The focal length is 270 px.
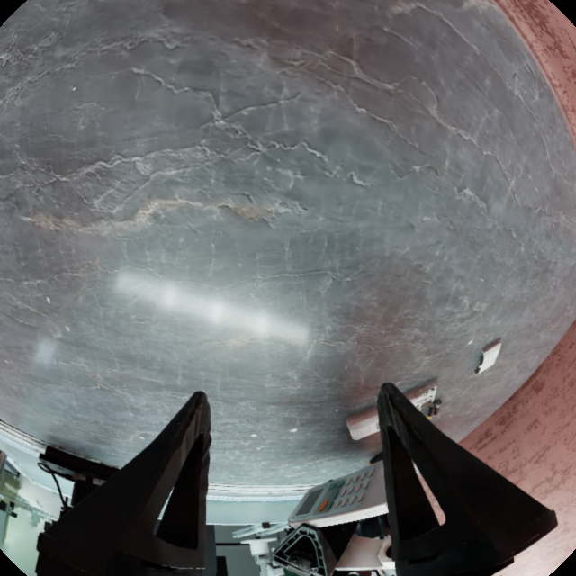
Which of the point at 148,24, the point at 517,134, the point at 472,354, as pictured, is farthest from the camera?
the point at 472,354

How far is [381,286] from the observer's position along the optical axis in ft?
0.636

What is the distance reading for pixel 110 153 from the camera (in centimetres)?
11.1

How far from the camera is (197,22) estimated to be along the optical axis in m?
0.082

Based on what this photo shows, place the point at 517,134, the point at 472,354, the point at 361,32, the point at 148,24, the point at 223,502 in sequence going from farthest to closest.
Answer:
the point at 223,502, the point at 472,354, the point at 517,134, the point at 361,32, the point at 148,24

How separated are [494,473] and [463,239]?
19.2 cm

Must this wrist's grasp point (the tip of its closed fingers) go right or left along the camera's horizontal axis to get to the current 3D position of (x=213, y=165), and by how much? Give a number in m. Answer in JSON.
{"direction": "left", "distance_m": 0.043}

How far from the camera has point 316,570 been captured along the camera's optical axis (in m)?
0.155

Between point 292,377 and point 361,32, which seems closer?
point 361,32

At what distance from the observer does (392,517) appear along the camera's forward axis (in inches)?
2.61

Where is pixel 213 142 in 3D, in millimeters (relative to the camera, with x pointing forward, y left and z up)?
(122, 39, 76)

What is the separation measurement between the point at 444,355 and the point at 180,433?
29.6cm

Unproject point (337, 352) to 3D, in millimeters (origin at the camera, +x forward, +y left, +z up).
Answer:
(225, -42, -56)

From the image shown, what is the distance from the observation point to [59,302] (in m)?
0.151

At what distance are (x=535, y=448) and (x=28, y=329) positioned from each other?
97.5 cm

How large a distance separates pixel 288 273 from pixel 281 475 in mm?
403

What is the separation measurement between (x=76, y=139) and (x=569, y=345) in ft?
3.036

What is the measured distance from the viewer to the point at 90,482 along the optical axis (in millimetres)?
268

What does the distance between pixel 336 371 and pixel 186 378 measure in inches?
5.35

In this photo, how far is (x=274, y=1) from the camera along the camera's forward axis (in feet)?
0.268

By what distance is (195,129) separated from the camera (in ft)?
0.382

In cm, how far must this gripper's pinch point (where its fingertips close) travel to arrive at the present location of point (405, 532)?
6.7

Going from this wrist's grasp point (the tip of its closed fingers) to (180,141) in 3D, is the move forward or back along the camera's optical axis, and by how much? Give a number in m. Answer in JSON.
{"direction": "forward", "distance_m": 0.022}

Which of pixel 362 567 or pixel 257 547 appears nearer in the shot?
pixel 362 567

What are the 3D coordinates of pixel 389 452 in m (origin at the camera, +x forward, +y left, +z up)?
(0.080, -0.037, -0.060)

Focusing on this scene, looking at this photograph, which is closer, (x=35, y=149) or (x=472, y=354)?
(x=35, y=149)

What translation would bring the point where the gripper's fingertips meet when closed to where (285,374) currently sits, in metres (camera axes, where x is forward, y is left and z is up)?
(0.133, 0.005, -0.032)
